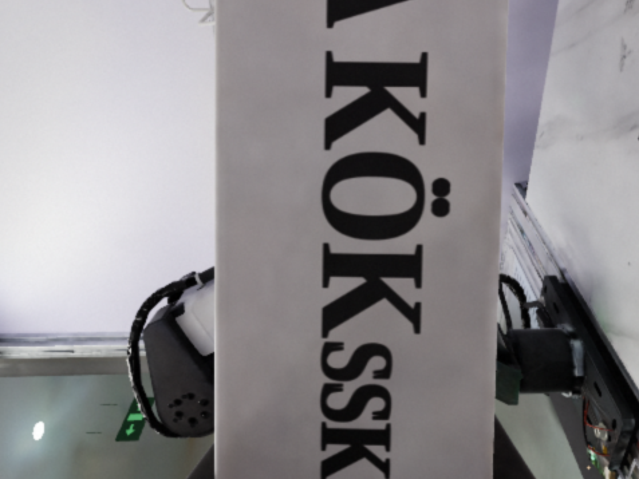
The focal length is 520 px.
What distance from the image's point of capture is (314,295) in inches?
2.55

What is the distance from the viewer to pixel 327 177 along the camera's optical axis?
2.48 inches

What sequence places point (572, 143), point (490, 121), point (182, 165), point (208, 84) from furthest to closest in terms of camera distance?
point (182, 165) > point (208, 84) > point (572, 143) > point (490, 121)

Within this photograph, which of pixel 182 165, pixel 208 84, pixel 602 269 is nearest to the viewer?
pixel 602 269

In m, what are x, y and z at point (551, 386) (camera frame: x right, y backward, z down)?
(0.221, -0.481, 0.137)

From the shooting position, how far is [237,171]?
0.211 ft

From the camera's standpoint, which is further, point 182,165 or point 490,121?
point 182,165

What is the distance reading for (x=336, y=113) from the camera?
6.2cm

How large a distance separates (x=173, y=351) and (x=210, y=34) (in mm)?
394

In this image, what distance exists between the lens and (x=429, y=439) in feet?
0.213

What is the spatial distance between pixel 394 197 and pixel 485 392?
26 millimetres

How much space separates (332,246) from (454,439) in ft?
0.092

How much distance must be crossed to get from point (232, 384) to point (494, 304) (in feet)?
0.111

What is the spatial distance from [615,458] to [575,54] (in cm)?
38.8

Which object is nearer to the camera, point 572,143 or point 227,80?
point 227,80

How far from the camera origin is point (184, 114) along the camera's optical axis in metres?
0.713

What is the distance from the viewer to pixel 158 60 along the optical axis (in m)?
0.675

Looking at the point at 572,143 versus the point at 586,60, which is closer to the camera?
the point at 586,60

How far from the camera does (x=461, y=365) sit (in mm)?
63

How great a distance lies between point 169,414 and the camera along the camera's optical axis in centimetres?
50.0

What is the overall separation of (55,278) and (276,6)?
0.916 m

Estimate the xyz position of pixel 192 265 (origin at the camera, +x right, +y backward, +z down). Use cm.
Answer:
(-19.3, -85.1, 3.7)

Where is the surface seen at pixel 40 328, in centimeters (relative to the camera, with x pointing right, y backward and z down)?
(-45.8, -94.4, 14.4)
